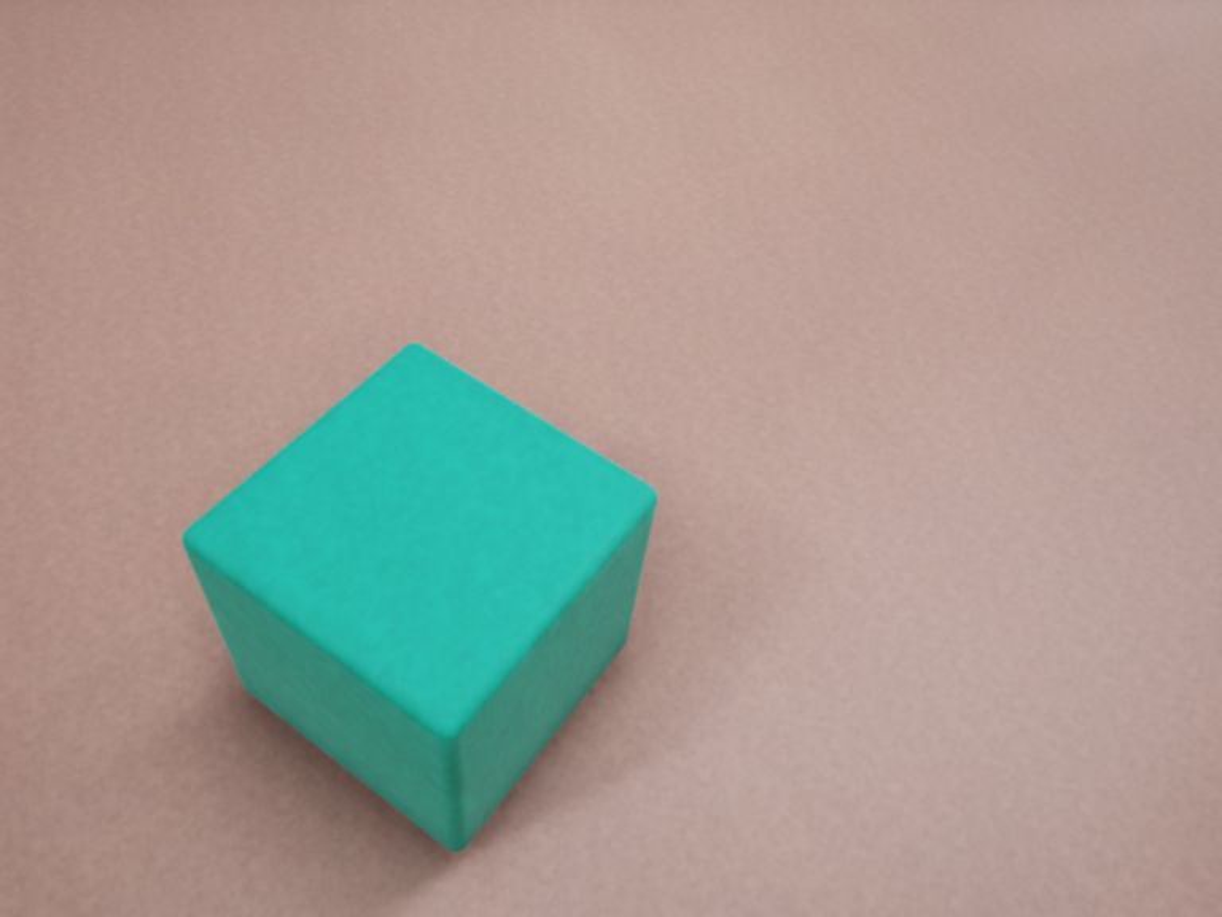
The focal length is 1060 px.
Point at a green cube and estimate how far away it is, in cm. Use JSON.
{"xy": [398, 580], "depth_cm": 14.6}
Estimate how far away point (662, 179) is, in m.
0.285
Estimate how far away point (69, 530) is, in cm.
20.3
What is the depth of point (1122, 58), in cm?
34.5
